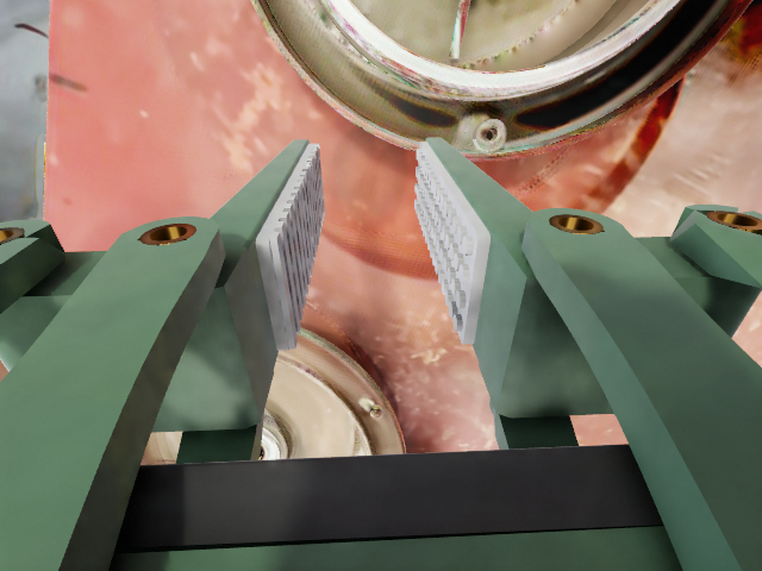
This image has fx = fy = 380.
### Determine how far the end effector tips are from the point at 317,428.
approx 165 mm

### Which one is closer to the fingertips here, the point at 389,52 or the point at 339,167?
My pick is the point at 389,52.

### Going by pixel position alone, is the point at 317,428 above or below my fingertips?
The point at 317,428 appears below the fingertips in the picture.

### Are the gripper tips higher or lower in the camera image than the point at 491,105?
In the camera image, the gripper tips appear lower than the point at 491,105.

